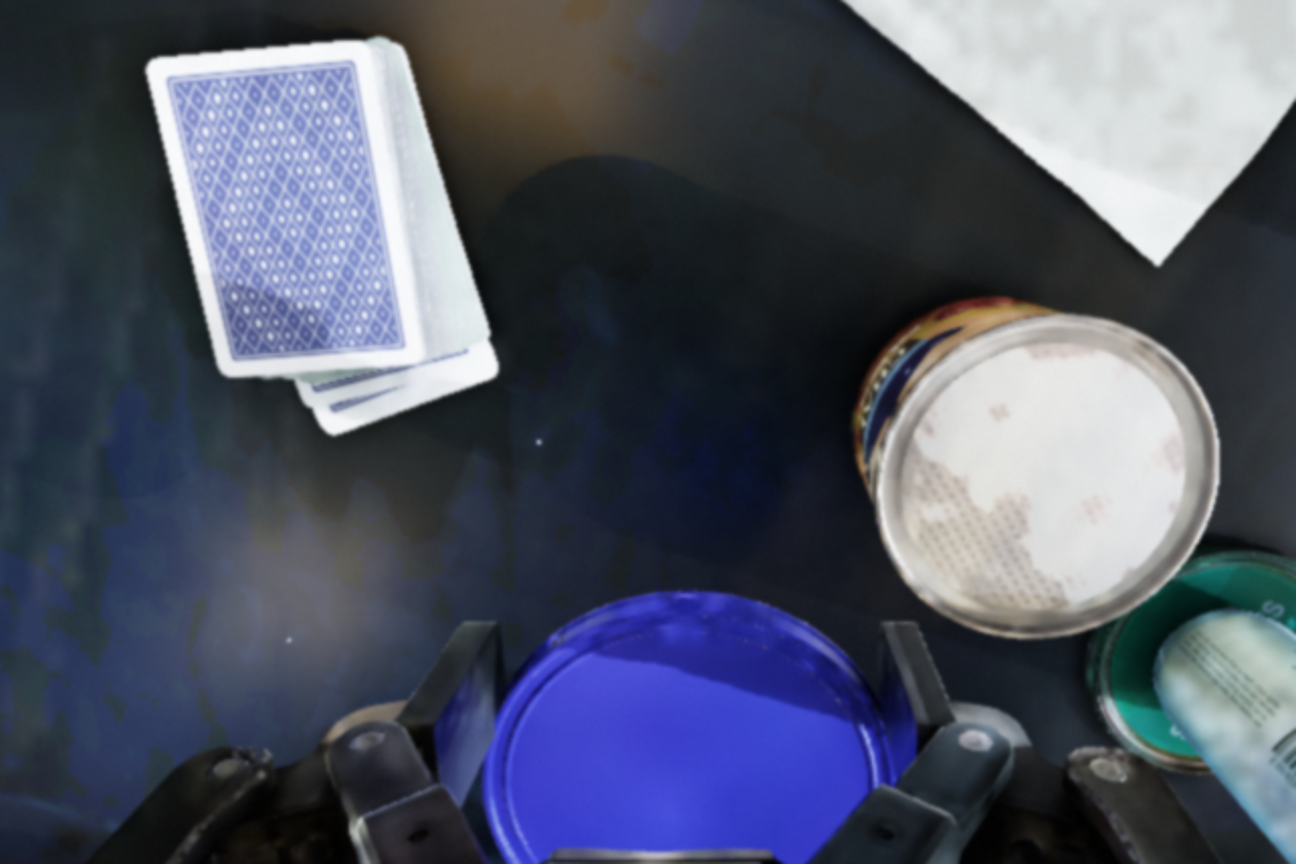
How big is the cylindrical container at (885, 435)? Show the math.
Physical span ≈ 9.5 cm
Edge pixels: (851, 430), (1208, 515)
Apparent span = √((1208 - 851)² + (515 - 430)²) = 367 px
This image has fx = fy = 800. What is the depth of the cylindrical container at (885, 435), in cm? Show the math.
Depth = focal length · physical span / apparent span = 800 · 9.5 / 367 = 20.7 cm
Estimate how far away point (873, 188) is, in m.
0.241
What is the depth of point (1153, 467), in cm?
20.2
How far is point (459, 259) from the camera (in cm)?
24.2
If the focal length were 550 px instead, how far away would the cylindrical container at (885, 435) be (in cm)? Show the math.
Depth = focal length · physical span / apparent span = 550 · 9.5 / 367 = 14.2 cm
